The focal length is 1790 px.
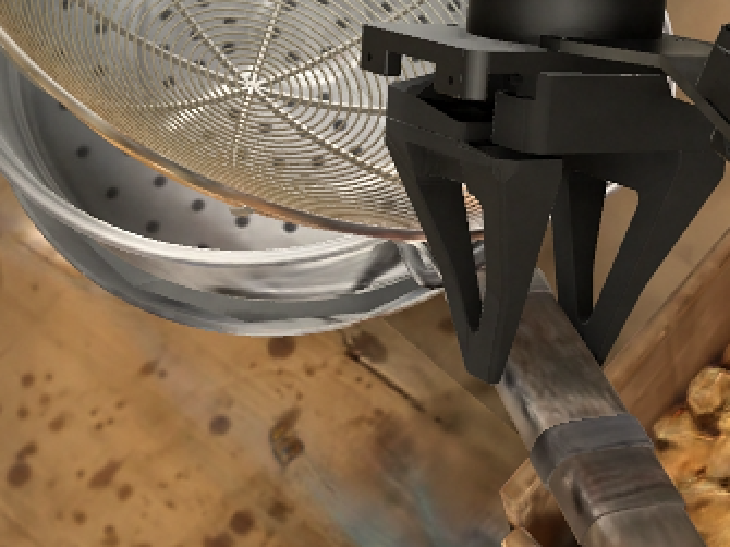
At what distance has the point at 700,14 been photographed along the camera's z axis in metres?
1.273

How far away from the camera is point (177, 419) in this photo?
3.976 ft

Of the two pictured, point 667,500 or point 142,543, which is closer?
point 667,500

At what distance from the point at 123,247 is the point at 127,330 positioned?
0.206 metres

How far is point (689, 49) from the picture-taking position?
480mm

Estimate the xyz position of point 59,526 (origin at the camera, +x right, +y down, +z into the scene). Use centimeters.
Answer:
(-20.2, 16.8, 119.8)

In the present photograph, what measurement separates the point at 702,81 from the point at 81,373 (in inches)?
33.34

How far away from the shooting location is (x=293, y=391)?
47.47 inches

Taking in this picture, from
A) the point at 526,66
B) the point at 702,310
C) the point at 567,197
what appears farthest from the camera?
the point at 702,310

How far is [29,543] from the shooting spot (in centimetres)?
119.7

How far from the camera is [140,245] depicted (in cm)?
104.2

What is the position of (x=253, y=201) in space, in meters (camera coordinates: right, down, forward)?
(-0.034, -0.022, 0.545)

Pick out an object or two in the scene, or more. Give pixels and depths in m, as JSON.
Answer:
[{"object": "large wire mesh strainer", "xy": [107, 114], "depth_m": 0.611}]

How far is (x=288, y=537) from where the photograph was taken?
1169 millimetres

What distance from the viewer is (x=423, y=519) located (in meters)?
1.158

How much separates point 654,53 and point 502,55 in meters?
0.040

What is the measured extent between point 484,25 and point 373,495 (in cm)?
70.2

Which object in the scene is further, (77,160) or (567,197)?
(77,160)
